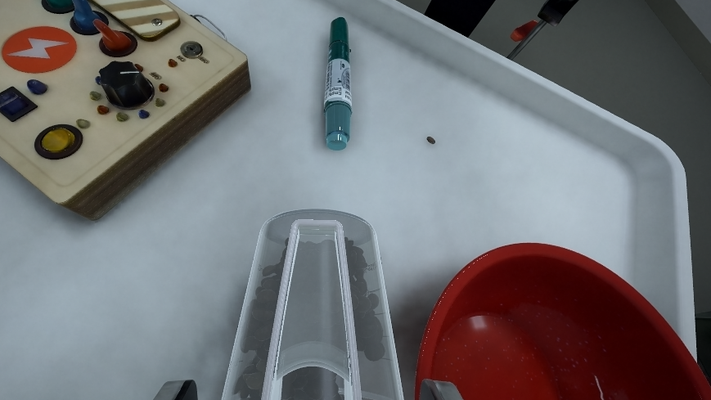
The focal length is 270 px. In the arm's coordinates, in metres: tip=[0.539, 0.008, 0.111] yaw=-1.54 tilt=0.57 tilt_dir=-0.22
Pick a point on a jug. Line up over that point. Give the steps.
Jug: at (290, 388)
Spot straight below the gripper: (300, 372)
Gap right in the image ≈ -0.003 m
Gap up in the image ≈ -0.005 m
Image right, in the arm's axes = (cos(yaw), sin(yaw)) = (cos(-1.54), sin(-1.54)) = (0.031, -1.000)
Image up, in the arm's axes = (-sin(yaw), cos(yaw)) = (1.000, 0.031)
Move = gap right × image right + gap up × image up = -0.003 × (0.031, -1.000) + (-0.005) × (1.000, 0.031) = (-0.005, 0.003) m
New position = tip + move = (0.539, 0.008) + (-0.005, 0.003) = (0.534, 0.011) m
Distance to move = √((-0.005)² + 0.003²) = 0.006 m
Already lined up (within 0.02 m)? 0.006 < 0.02, so yes
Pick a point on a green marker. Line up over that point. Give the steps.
Green marker: at (336, 141)
Spot straight below the gripper: (300, 372)
Gap right in the image ≈ 0.028 m
Gap up in the image ≈ 0.135 m
Image right, in the arm's axes = (cos(yaw), sin(yaw)) = (cos(-1.54), sin(-1.54)) = (0.031, -1.000)
Image up, in the arm's axes = (-sin(yaw), cos(yaw)) = (1.000, 0.031)
Move = gap right × image right + gap up × image up = 0.028 × (0.031, -1.000) + 0.135 × (1.000, 0.031) = (0.136, -0.024) m
New position = tip + move = (0.539, 0.008) + (0.136, -0.024) = (0.675, -0.016) m
Distance to move = √(0.136² + (-0.024)²) = 0.138 m
Already lined up (within 0.02 m)? 0.138 ≥ 0.02, so no
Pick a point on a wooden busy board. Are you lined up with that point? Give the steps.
Wooden busy board: at (117, 100)
Spot straight below the gripper: (300, 372)
Gap right in the image ≈ -0.113 m
Gap up in the image ≈ 0.138 m
Image right, in the arm's axes = (cos(yaw), sin(yaw)) = (cos(-1.54), sin(-1.54)) = (0.031, -1.000)
Image up, in the arm's axes = (-sin(yaw), cos(yaw)) = (1.000, 0.031)
Move = gap right × image right + gap up × image up = -0.113 × (0.031, -1.000) + 0.138 × (1.000, 0.031) = (0.134, 0.117) m
New position = tip + move = (0.539, 0.008) + (0.134, 0.117) = (0.673, 0.125) m
Distance to move = √(0.134² + 0.117²) = 0.178 m
Lined up (within 0.02 m)? 0.178 ≥ 0.02, so no
